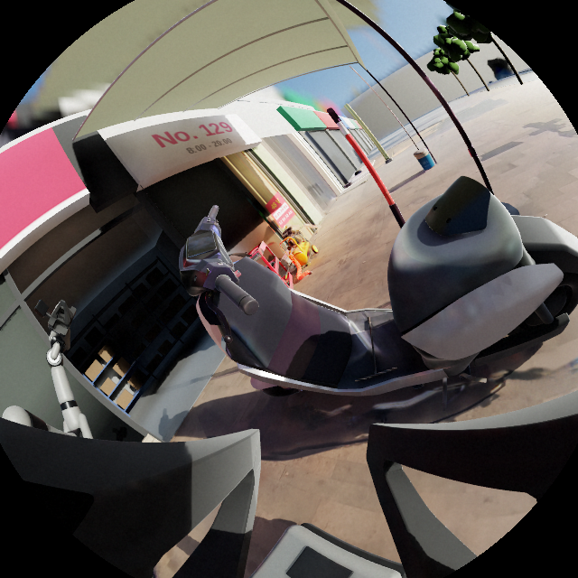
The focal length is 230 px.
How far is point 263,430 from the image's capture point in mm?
1300

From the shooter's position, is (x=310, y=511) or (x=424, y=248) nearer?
(x=424, y=248)

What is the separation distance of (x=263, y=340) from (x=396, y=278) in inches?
19.01

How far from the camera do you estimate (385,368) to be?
2.586 ft

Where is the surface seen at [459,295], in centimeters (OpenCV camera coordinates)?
(34.4, 1.4, 36.6)

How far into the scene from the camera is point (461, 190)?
14.29 inches

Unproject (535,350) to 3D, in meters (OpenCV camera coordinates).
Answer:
(1.004, 0.252, 0.496)

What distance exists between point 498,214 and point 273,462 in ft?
4.742

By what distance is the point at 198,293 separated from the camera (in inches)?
26.25

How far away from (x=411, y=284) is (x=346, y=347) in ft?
1.765

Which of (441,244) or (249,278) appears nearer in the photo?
(441,244)

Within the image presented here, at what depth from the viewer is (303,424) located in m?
1.140

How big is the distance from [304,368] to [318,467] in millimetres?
551

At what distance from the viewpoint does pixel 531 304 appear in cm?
29.6

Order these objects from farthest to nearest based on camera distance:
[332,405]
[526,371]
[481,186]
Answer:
[332,405] → [526,371] → [481,186]

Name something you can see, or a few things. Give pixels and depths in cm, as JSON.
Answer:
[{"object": "dark pole", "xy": [456, 122], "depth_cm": 74.1}, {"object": "scooter handlebar", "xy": [203, 257], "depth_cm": 57.2}]

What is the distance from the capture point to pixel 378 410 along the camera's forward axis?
35.89 inches

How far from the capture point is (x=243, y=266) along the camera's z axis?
0.804 metres
